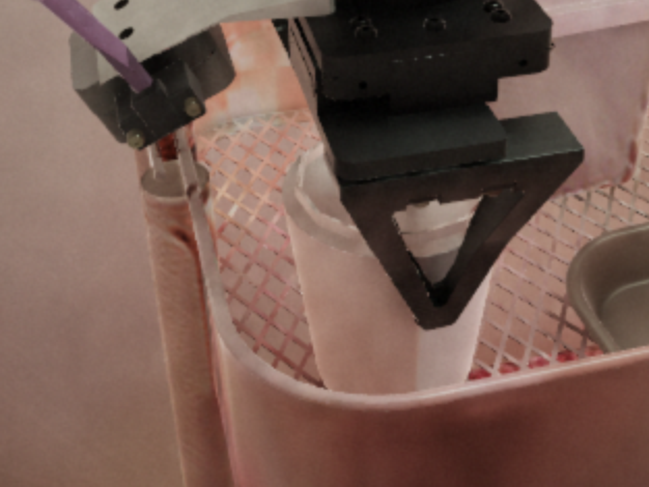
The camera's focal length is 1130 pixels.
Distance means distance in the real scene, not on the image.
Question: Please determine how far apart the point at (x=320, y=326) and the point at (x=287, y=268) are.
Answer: 0.324 m

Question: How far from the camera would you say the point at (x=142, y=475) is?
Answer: 0.817 m

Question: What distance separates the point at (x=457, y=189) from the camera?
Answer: 0.301 m

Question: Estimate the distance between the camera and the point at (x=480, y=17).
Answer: 0.306 m

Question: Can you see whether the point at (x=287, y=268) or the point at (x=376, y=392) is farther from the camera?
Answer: the point at (x=287, y=268)

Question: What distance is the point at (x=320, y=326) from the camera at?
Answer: 0.396 m

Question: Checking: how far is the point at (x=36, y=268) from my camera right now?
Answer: 0.694 m

